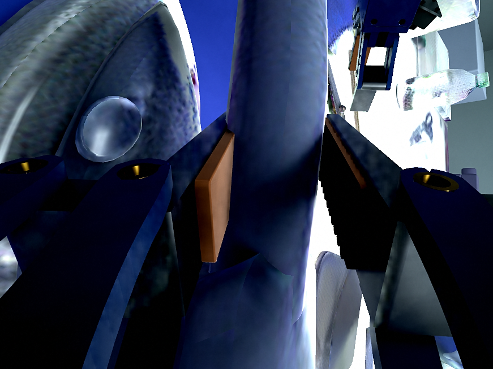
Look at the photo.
Input: So how far away from us is the translucent bottle seen at (x=458, y=83) in this picture? Give it in inches. Just the number.
Output: 23.5
Input: The translucent bottle seen at (x=458, y=83) — how wide is it in reality? Give it in inches. Just the number.
Output: 3.2
